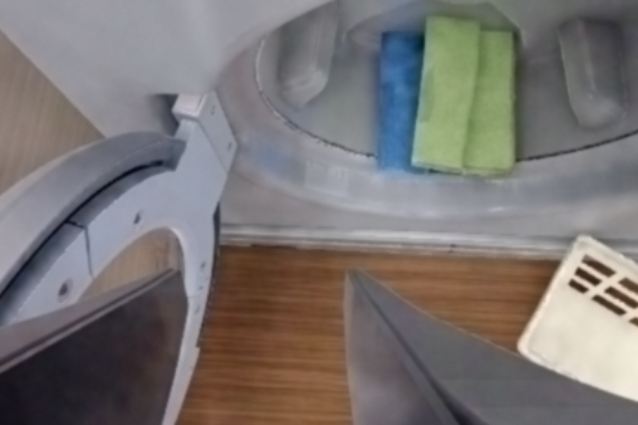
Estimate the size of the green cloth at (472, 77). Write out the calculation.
True size ≈ 10.3 cm
Endpoints: (462, 174), (478, 22)
Size in the image = sqrt((478 - 462)^2 + (174 - 22)^2) = 153 px
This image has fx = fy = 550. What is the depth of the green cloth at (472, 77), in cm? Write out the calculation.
Distance from the camera = focal length * true size / size in the image = 550 * 10.3 / 153 = 37.0 cm
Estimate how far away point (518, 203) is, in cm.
37.8
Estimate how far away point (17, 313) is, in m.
0.145
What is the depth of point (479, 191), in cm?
38.9
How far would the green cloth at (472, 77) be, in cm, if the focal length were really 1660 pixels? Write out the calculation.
Distance from the camera = focal length * true size / size in the image = 1660 * 10.3 / 153 = 111.8 cm
